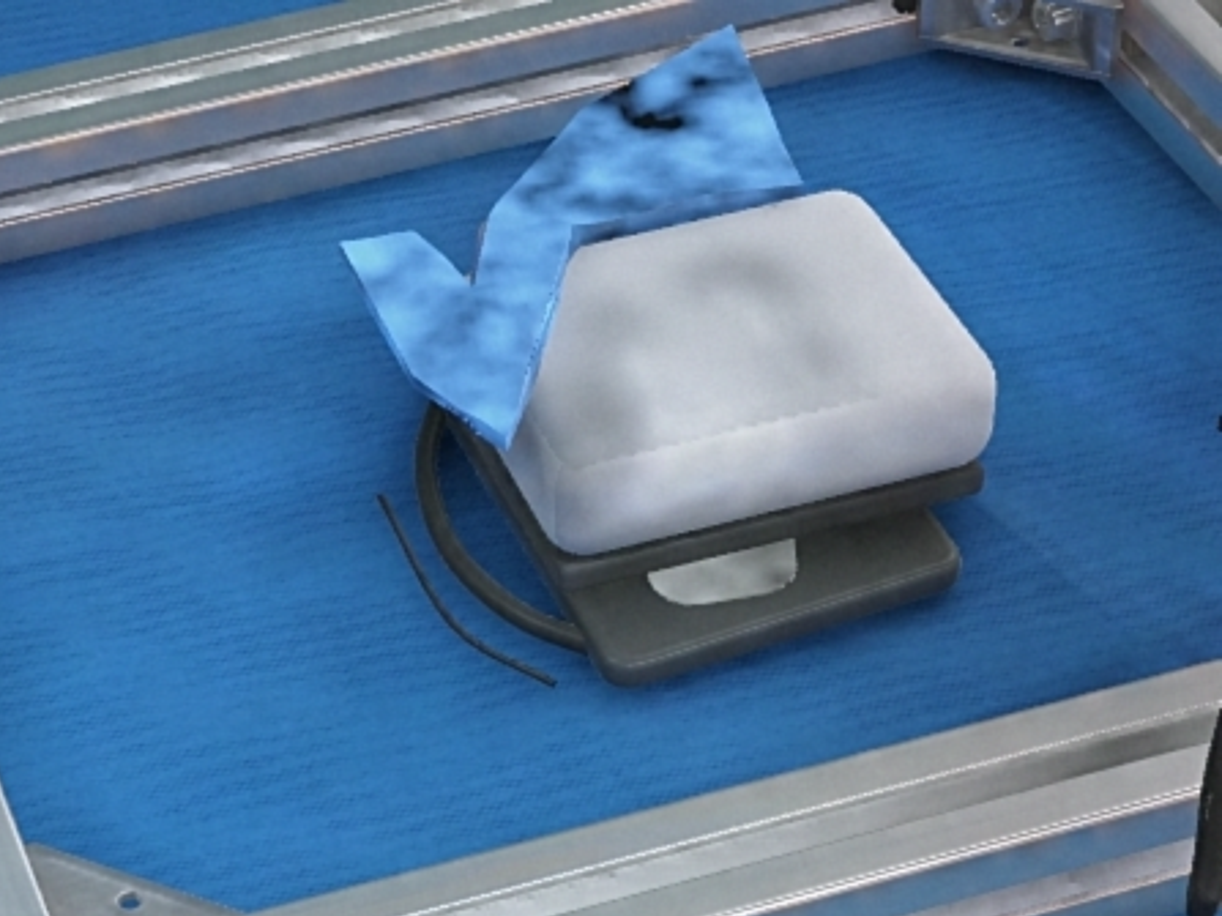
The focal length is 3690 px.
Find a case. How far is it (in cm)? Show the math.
Position in the image: (851, 351)
Endpoints: (487, 464), (893, 236)
Size in the image = sqrt((893 - 487)**2 + (464 - 236)**2) = 466 px
Real size ~ 9.2 cm
Distance = focal length * real size / size in the image = 3690 * 9.2 / 466 = 72.8 cm
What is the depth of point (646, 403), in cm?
69.9
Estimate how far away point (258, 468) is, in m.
0.76
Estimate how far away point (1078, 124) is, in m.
0.83
